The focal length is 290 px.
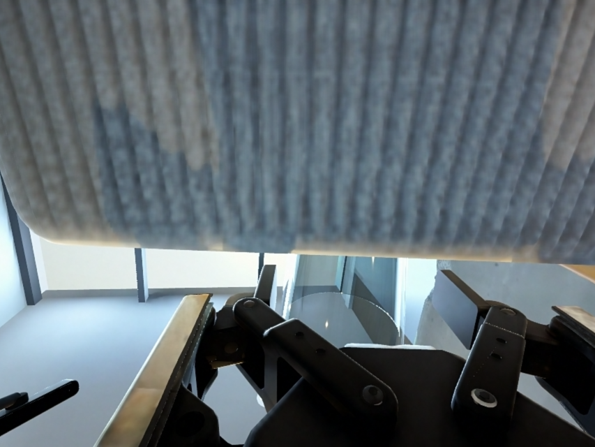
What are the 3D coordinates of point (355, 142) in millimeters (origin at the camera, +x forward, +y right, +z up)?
(71, 15, 20)

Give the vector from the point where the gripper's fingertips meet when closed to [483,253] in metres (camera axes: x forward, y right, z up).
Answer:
(-0.083, 0.024, 0.019)

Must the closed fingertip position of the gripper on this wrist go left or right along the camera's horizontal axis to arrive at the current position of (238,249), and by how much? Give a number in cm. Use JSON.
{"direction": "left", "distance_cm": 4.9}

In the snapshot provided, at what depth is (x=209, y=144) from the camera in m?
0.072

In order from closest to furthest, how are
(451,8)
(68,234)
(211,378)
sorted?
(451,8) → (68,234) → (211,378)

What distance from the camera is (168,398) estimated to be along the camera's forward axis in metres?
0.066

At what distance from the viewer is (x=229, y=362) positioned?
0.106m

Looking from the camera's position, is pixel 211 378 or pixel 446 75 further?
pixel 211 378

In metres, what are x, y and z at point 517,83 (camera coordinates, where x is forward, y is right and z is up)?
(0.065, 0.051, 0.032)

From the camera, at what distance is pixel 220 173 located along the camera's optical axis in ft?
0.241

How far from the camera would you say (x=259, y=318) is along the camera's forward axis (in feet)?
0.327

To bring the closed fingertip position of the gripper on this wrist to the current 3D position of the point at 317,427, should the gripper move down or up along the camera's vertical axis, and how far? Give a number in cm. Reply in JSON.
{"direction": "down", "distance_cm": 1.8}

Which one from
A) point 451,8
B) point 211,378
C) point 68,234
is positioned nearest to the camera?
point 451,8

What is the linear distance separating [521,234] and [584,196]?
0.018 meters

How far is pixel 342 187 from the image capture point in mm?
75

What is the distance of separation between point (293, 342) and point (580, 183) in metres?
0.089

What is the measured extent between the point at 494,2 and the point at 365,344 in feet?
0.313

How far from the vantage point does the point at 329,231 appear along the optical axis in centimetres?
8.1

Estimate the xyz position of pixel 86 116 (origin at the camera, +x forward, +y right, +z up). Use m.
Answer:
(0.069, -0.050, 0.025)

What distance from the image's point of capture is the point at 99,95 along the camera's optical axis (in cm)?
6.7

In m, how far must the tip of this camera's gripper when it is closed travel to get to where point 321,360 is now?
0.095

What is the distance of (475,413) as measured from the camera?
6.3cm

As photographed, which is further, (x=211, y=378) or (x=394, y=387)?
(x=211, y=378)

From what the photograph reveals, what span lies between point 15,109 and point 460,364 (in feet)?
0.447

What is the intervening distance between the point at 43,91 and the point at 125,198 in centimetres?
2.9
